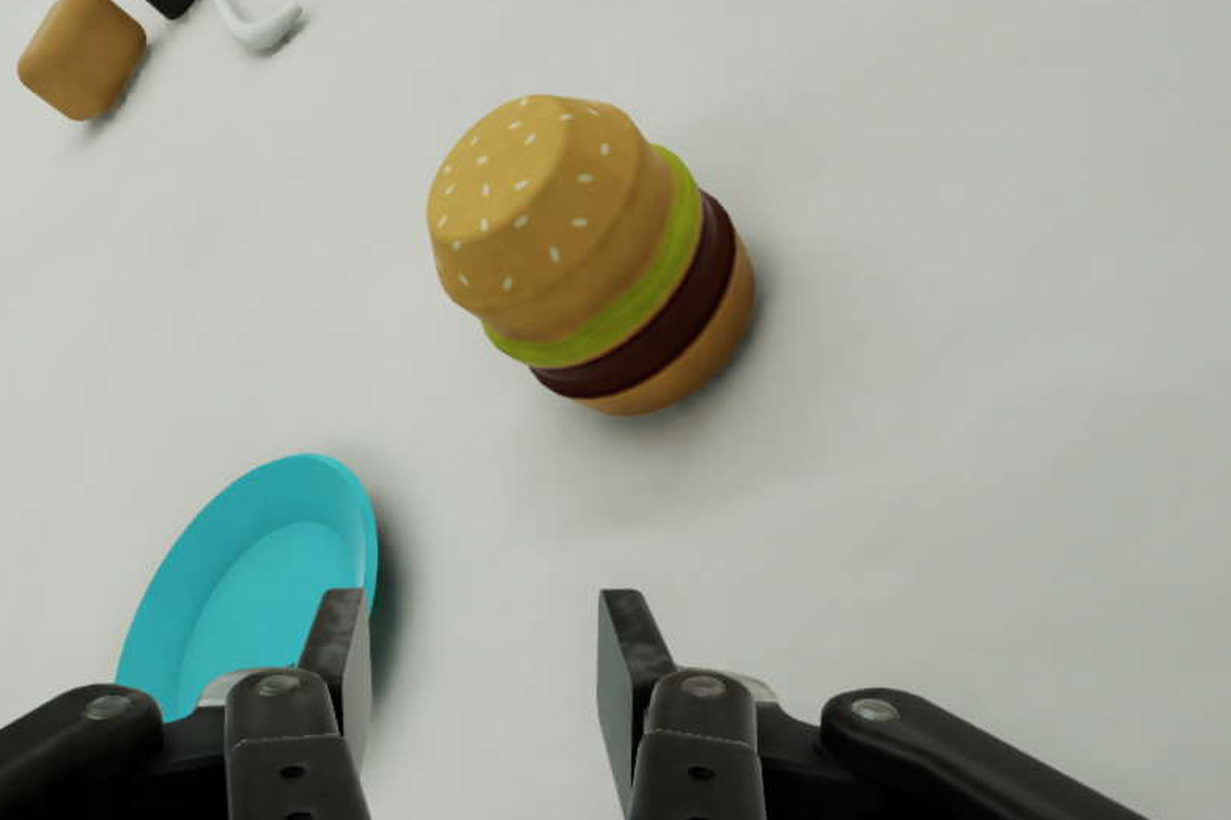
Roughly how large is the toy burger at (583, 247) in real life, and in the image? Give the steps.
Actual size ~ 6.9 cm
Opposite edges: (467, 132), (711, 375)
Size in pixels = sqrt((711 - 467)**2 + (375 - 132)**2) = 344 px
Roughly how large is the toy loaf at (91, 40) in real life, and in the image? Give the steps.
Actual size ~ 6.4 cm
Opposite edges: (52, 105), (114, 3)
Size in pixels = sqrt((114 - 52)**2 + (105 - 3)**2) = 119 px
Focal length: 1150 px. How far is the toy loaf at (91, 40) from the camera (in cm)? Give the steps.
Distance from the camera = focal length * actual size / size in pixels = 1150 * 6.4 / 119 = 61.8 cm
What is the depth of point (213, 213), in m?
0.46
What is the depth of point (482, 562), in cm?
25.5
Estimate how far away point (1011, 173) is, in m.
0.21
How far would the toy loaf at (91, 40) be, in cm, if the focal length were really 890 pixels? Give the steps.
Distance from the camera = focal length * actual size / size in pixels = 890 * 6.4 / 119 = 47.9 cm
